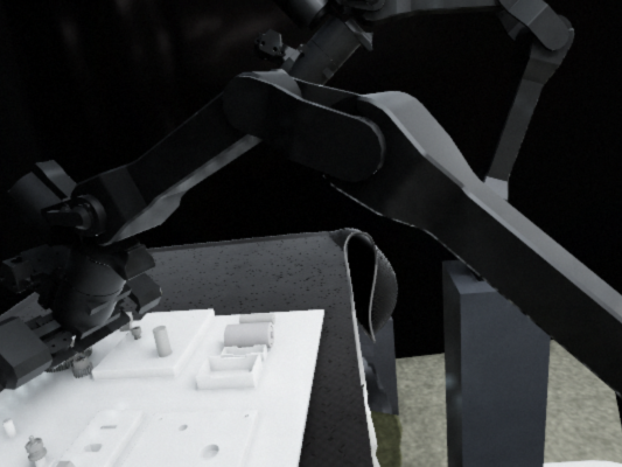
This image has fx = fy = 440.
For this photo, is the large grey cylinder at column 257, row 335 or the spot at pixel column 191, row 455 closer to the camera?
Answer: The spot at pixel column 191, row 455
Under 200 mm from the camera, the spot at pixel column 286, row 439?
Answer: No
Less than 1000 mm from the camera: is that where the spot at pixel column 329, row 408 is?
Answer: Yes
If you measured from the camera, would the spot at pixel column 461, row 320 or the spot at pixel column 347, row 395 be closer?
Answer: The spot at pixel column 347, row 395
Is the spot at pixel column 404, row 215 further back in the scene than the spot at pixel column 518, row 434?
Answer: No
